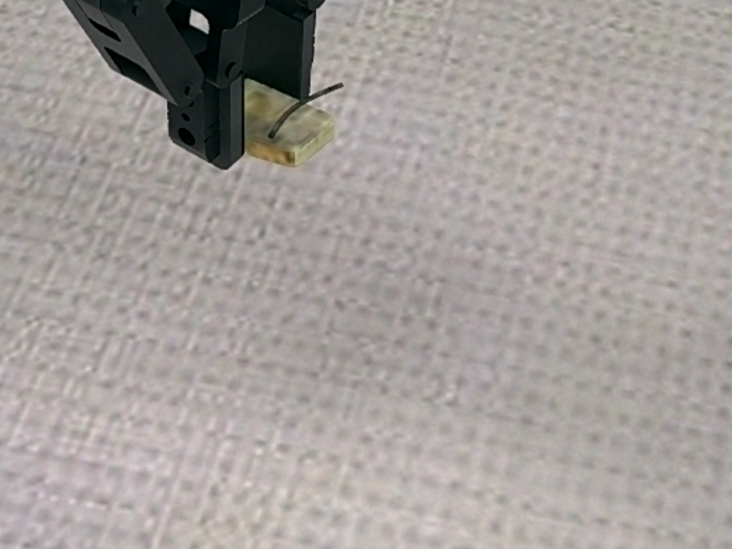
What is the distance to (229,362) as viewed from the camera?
680 mm

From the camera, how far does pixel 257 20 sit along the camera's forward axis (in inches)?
23.77

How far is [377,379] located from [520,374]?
49mm

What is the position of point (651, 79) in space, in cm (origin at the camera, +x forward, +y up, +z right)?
(80.6, 7.9, 11.5)

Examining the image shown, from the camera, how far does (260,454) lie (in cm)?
65.2

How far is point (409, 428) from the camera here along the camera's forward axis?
2.175 feet

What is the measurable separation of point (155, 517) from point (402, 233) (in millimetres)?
157

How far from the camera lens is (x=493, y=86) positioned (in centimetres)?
79.7

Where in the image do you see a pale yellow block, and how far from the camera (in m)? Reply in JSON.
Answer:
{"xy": [299, 129], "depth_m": 0.602}

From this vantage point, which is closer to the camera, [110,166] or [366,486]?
[366,486]

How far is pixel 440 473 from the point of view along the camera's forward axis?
65.0 centimetres

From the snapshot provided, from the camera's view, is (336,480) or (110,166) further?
(110,166)

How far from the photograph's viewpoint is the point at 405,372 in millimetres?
681

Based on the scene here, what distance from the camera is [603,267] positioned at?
72.4cm

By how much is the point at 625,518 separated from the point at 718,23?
0.28m

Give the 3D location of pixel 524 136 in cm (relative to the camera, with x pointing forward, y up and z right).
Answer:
(77.5, 5.3, 6.1)

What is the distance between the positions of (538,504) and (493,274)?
106mm

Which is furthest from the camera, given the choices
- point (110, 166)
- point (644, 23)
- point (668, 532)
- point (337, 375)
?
point (644, 23)
